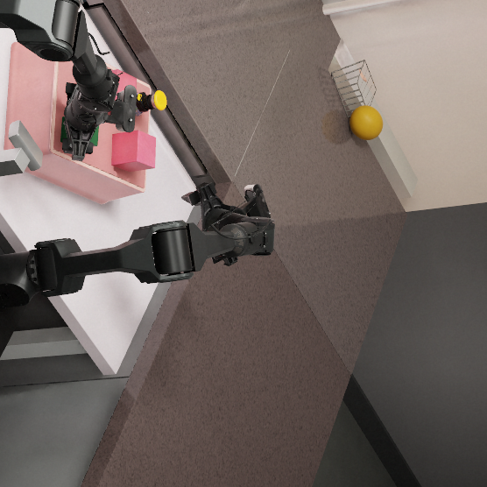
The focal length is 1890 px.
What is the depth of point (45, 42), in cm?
290.2
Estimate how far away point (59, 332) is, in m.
3.751
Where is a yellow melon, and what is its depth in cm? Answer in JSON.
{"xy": [364, 120], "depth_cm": 427.4}
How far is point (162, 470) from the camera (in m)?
3.553
